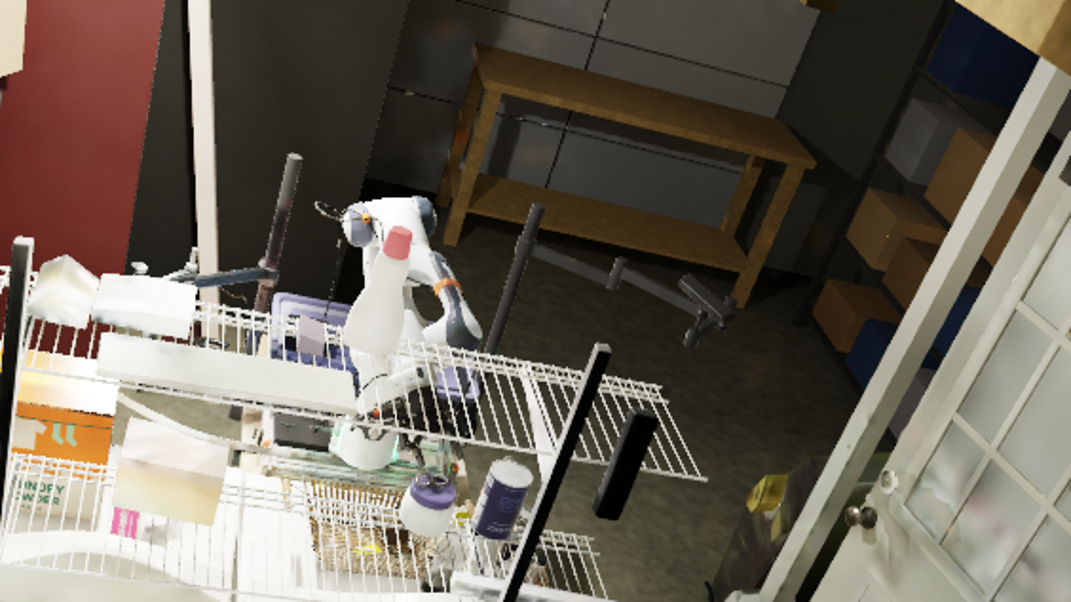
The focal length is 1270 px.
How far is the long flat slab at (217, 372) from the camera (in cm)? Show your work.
True size ≈ 39.7 cm
Opposite edges: (98, 354), (354, 394)
Size in the image = √((354 − 98)² + (394 − 354)²) = 259 px
Depth = focal length × true size / size in the image = 1270 × 39.7 / 259 = 194.7 cm
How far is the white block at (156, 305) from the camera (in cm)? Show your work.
True size ≈ 15.3 cm
Opposite edges: (97, 294), (191, 312)
Size in the image = √((191 − 97)² + (312 − 294)²) = 96 px
Depth = focal length × true size / size in the image = 1270 × 15.3 / 96 = 202.4 cm
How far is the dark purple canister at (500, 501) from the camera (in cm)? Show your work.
True size ≈ 16.2 cm
Opposite edges: (487, 538), (516, 461)
Size in the image = √((516 − 487)² + (538 − 461)²) = 82 px
Depth = focal length × true size / size in the image = 1270 × 16.2 / 82 = 250.9 cm
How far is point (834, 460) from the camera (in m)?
3.930
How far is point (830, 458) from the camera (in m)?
3.954
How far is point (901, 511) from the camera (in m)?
3.161
